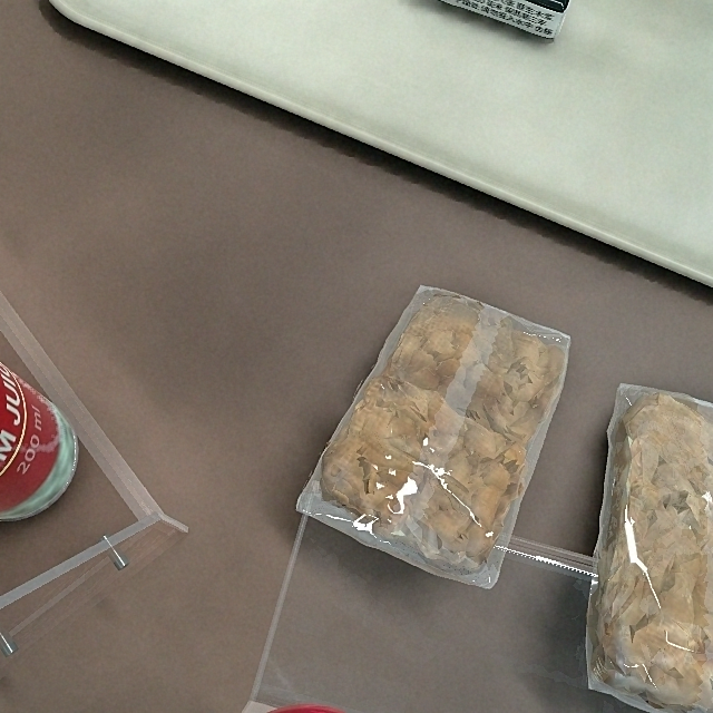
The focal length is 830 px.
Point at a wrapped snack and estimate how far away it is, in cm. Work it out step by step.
Position in the image: (466, 438)
Opposite edges: (353, 398), (534, 467)
Size in the image = sqrt((534 - 353)^2 + (467 - 398)^2) = 194 px
Physical size: about 6.6 cm
Distance from the camera = focal length * physical size / size in the image = 830 * 6.6 / 194 = 28.2 cm
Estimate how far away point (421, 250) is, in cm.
35.4
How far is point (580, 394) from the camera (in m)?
0.338
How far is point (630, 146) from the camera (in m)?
0.369
